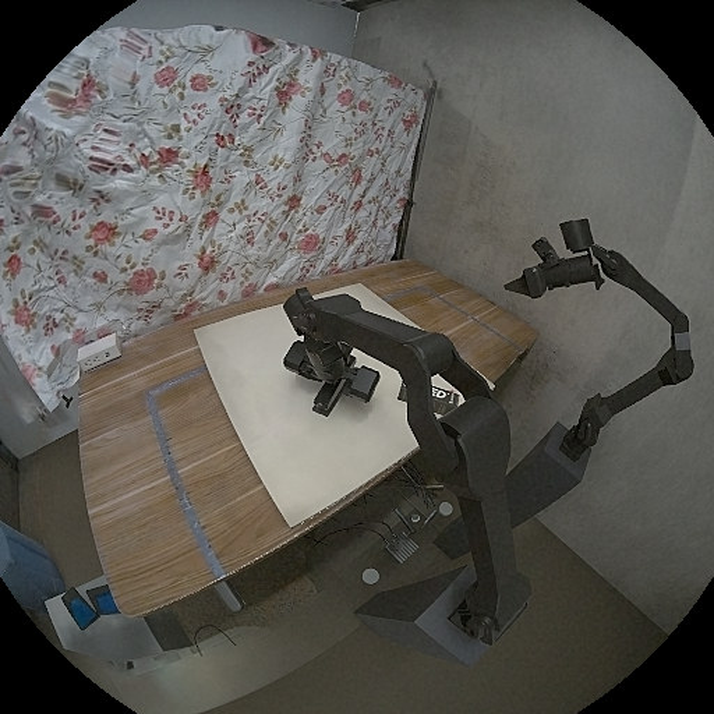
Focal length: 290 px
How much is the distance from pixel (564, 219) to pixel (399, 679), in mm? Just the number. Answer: 1903
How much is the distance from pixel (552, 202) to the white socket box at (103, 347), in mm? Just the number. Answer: 1542
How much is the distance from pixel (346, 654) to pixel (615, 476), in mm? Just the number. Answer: 1369
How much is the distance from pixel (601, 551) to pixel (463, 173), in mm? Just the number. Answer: 2041
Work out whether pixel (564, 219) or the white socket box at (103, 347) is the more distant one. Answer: pixel (564, 219)
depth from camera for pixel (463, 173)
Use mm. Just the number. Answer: 1013
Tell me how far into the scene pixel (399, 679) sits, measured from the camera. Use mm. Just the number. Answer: 624
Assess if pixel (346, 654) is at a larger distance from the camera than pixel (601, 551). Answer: No.
